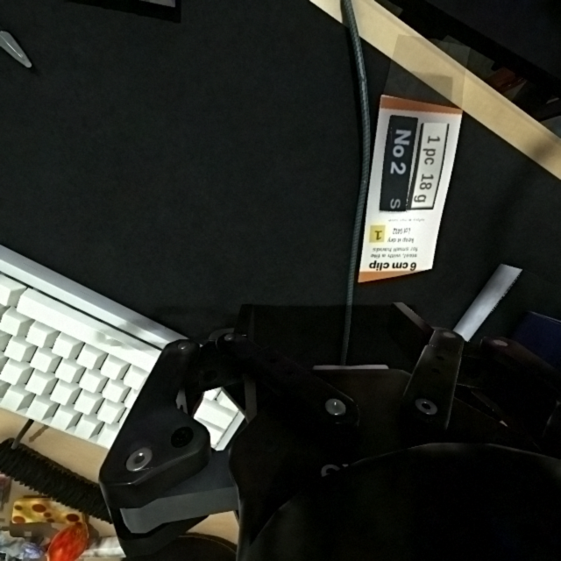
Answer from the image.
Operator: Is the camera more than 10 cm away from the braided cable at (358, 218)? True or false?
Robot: true
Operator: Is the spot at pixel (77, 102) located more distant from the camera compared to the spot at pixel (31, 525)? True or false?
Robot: false
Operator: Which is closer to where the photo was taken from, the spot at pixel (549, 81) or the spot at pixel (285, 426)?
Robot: the spot at pixel (285, 426)
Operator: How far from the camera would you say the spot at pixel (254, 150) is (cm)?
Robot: ~18.2 cm
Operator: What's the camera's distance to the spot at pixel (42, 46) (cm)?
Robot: ~16.1 cm
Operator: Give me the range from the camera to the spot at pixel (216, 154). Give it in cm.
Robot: ~18.2 cm
